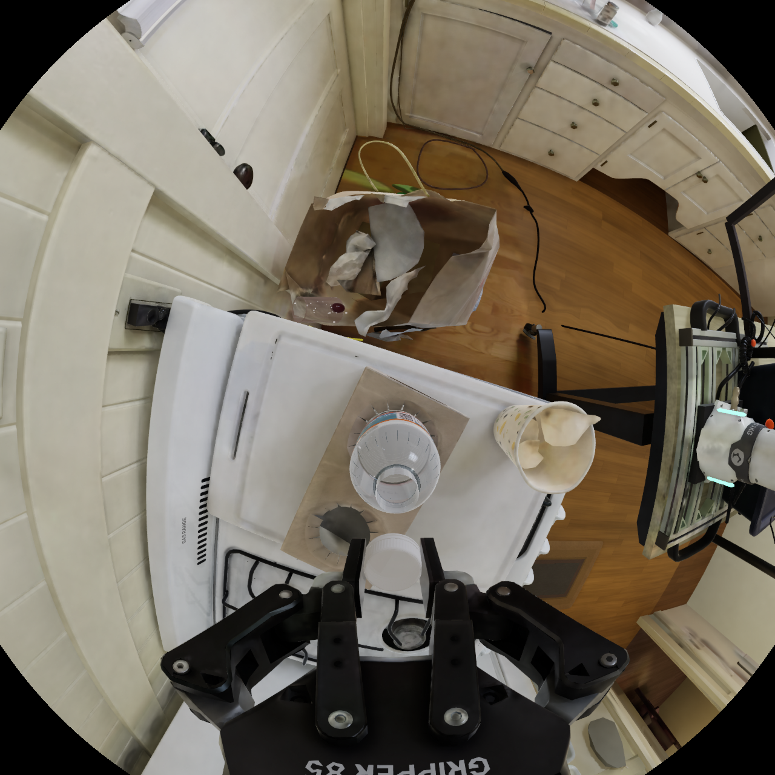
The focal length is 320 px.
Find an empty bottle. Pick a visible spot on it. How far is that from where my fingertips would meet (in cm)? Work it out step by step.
Where the fingertips would meet: pixel (392, 553), depth ≈ 14.5 cm
Empty bottle: pixel (392, 485), depth ≈ 26.8 cm
Ahead = object depth − fingertip depth = 26.8 − 14.5 = 12.3 cm
Right of the fingertips ≈ 0.2 cm
Down from the fingertips ≈ 0.2 cm
Straight-line distance = √(ahead² + right² + down²) = √(12.3² + 0.2² + 0.2²) = 12.3 cm
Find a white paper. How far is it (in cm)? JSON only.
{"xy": [389, 235], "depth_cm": 52.8}
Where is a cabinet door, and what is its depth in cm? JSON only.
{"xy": [654, 153], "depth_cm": 77.3}
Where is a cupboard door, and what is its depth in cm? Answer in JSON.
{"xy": [474, 89], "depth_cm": 87.0}
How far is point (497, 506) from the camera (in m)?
0.38
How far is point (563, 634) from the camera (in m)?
0.07
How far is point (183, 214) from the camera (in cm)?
29.0
